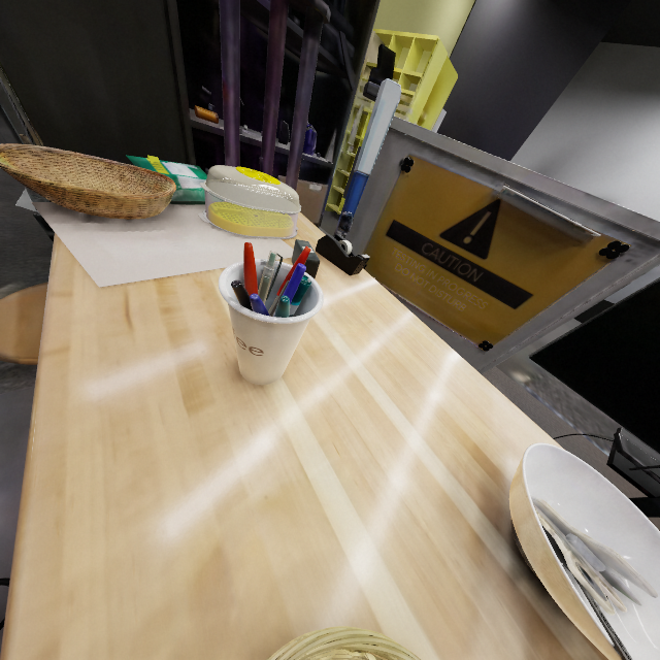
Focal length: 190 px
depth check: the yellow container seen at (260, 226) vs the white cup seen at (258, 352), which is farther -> the yellow container
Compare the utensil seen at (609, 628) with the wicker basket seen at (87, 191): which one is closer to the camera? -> the utensil
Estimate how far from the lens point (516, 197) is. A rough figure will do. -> 77 centimeters
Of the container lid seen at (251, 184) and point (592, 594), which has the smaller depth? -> point (592, 594)
